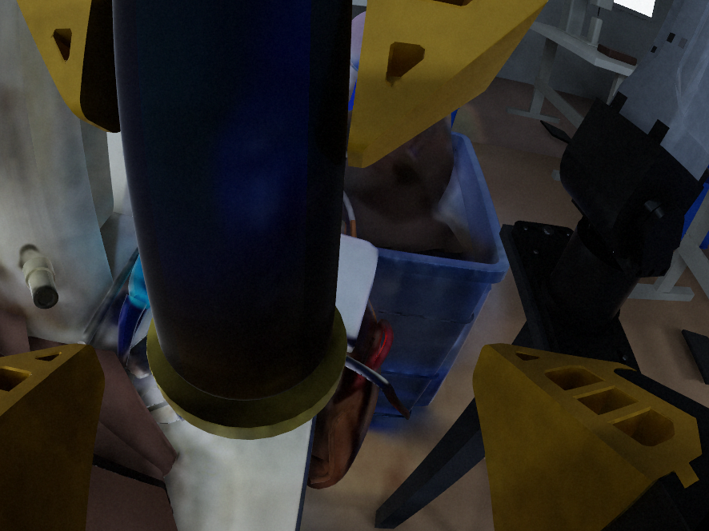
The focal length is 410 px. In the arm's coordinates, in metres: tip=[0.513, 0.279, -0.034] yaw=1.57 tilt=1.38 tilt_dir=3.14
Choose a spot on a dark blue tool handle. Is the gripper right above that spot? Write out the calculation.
Dark blue tool handle: pixel (129, 323)
Where the gripper would land: (286, 388)
Offset right in the image ≈ -0.103 m
Offset up in the image ≈ 0.102 m
Image right, in the arm's axes = (cos(yaw), sin(yaw)) = (cos(1.57), sin(1.57)) = (0.001, 1.000)
Image up, in the arm's axes = (-sin(yaw), cos(yaw)) = (-1.000, 0.001)
Move = offset right · image right + offset up · image up = -0.103 · (0.001, 1.000) + 0.102 · (-1.000, 0.001) = (-0.102, -0.103) m
Target = tip + move = (0.513, 0.279) + (-0.102, -0.103) = (0.411, 0.176) m
Distance to move = √((-0.102)² + (-0.103)²) = 0.145 m
Lined up (within 0.02 m)? 0.145 ≥ 0.02, so no
